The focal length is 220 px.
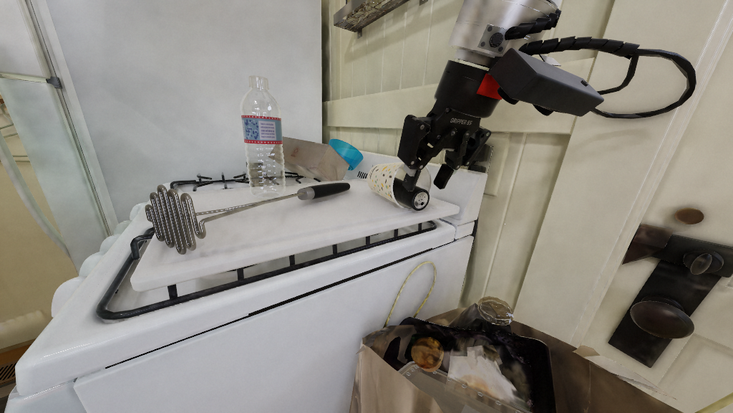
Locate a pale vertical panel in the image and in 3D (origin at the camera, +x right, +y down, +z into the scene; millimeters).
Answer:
(71, 179), at (-728, -66, 532)

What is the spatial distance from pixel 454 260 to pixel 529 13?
0.38 metres

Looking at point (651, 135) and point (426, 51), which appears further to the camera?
point (426, 51)

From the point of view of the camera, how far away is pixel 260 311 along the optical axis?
0.24 metres

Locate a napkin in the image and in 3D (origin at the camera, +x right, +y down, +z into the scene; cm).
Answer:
(483, 375), at (17.1, 24.6, 31.5)

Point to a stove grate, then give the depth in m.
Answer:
(107, 295), 0.208 m

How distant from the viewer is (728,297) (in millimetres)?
315

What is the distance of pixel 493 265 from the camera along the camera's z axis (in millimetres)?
475

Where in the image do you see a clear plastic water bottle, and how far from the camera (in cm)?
(264,181), 37.3 cm

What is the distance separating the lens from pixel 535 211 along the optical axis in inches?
15.59

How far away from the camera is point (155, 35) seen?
553 mm

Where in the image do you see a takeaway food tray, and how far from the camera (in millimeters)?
(537, 353), 301 millimeters

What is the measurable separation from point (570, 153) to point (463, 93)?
0.23 metres

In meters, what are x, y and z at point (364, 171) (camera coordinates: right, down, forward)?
(-0.006, -0.112, 0.686)

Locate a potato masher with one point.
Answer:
[168,209]

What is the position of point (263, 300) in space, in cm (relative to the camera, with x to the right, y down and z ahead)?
(-11.3, 10.3, 23.6)

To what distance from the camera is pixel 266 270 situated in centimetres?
30.1

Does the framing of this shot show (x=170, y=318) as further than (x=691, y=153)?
No

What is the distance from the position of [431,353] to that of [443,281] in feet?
0.44

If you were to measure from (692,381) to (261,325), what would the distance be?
684 millimetres

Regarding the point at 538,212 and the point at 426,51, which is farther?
the point at 426,51

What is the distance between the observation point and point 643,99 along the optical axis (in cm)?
26.9

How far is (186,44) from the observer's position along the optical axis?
0.59 meters
